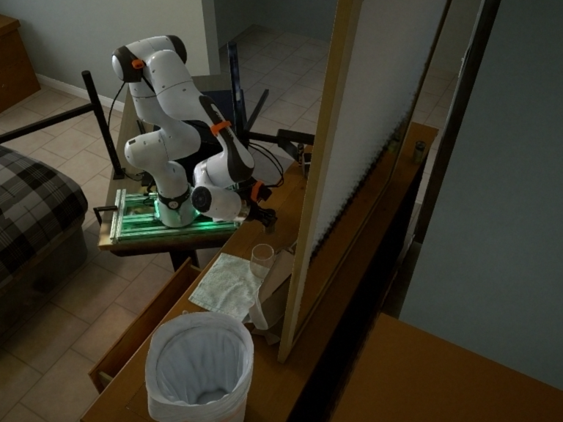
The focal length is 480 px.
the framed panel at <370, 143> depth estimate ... 1.2 metres
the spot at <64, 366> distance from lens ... 2.3 metres
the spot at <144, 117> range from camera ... 1.5 metres
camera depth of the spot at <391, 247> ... 2.2 metres
